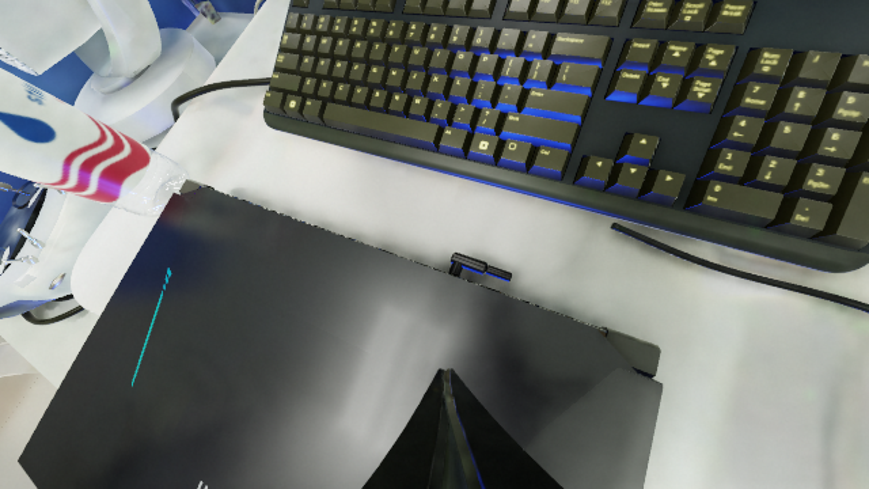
Q: How far ahead of the fingertips is the spot at [397, 280], measured along the gripper's pointing direction? I need it in cm.
A: 6.6
Q: How far ahead of the fingertips is the spot at [797, 116], measured along the gripper's pointing direction? I need it in cm.
A: 6.3
Q: How far ahead of the fingertips is the spot at [318, 325], measured along the gripper's pointing direction? I need it in cm.
A: 6.3
Q: Is the spot at [397, 280] further left than the gripper is?
A: yes
Q: Which way to the spot at [797, 116] from the tool tip, left or right?
A: right
Q: how far is the spot at [318, 325] off the gripper centerline, left or right? I need it in cm.
A: 7.3 to the left
Q: Robot, how far up or down in your own frame do you need to shift to line up with the spot at [397, 280]? I need it in cm.
A: 1.7 up
